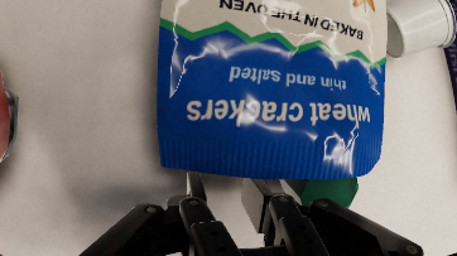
What's the forward offset of point 182,177 from the fingertips along the tool axis?
Answer:
15 mm
does the gripper's pointing line pass within 10 mm of point 182,177
Return a boolean.
Answer:
false
